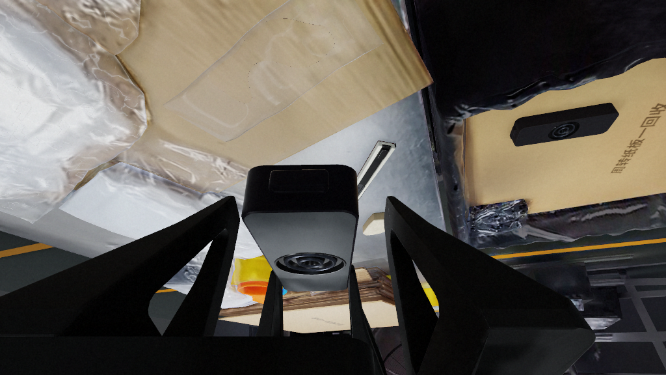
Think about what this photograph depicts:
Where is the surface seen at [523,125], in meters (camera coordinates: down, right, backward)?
(-0.089, 0.276, -0.429)

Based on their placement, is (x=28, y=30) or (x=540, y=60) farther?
(x=540, y=60)

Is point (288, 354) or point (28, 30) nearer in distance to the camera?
point (288, 354)

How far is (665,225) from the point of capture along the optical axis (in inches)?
23.69

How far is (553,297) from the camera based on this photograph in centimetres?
5.5

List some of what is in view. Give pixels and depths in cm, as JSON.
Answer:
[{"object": "clear plastic bag", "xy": [293, 35], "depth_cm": 18.5}, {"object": "trimming knife", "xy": [379, 155], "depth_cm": 31.9}]

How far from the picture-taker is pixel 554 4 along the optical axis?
38.0 centimetres

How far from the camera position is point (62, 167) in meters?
0.297

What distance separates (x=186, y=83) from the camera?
246 millimetres

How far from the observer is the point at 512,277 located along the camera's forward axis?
0.062 meters

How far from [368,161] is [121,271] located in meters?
0.285

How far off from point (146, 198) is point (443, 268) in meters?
0.397

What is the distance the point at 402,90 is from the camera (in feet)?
0.827

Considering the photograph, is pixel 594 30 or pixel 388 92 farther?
pixel 594 30

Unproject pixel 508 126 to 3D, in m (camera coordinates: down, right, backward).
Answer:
(-0.093, 0.270, -0.452)

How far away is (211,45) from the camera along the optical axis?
21.8cm

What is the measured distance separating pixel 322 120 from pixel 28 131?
239 mm

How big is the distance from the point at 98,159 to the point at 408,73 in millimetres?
321
